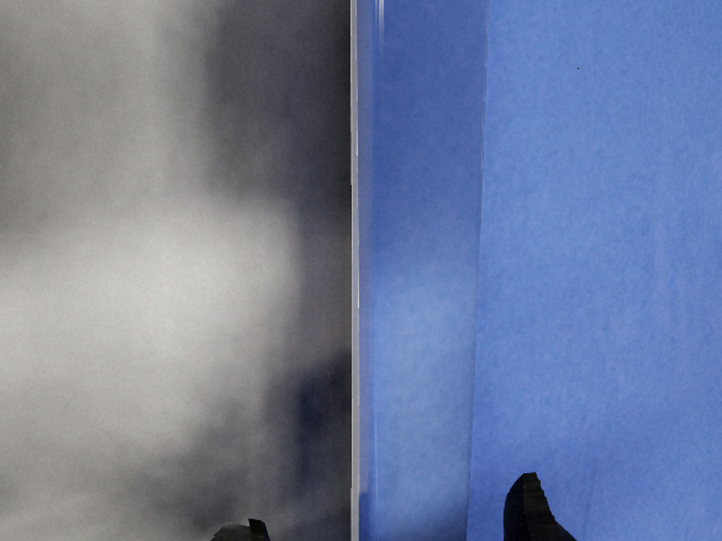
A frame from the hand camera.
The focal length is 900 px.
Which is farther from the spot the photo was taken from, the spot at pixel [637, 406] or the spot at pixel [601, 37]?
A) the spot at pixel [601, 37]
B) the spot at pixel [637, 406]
B
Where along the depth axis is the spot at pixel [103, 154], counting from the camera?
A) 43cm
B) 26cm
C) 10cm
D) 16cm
C
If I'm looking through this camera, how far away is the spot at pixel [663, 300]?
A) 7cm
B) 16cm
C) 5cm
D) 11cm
B
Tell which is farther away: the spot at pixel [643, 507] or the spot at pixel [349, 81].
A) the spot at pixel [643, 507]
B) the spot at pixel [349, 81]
A
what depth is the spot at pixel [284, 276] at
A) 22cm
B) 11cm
B
